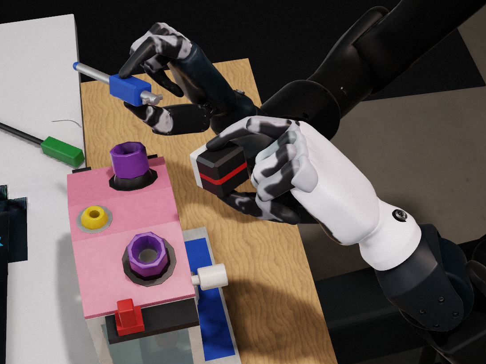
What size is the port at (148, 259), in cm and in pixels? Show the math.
True span ≈ 4.1 cm
Edges: (143, 232), (151, 275)
Apparent span = √((151 − 143)² + (275 − 232)²) = 44 px
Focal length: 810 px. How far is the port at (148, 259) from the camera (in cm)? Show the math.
Depth = focal length × true span ÷ apparent span = 810 × 4.1 ÷ 44 = 75.5 cm
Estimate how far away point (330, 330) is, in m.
1.120
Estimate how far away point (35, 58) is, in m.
1.233
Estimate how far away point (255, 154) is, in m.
0.880
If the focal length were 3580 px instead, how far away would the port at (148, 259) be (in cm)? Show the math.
Depth = focal length × true span ÷ apparent span = 3580 × 4.1 ÷ 44 = 333.6 cm
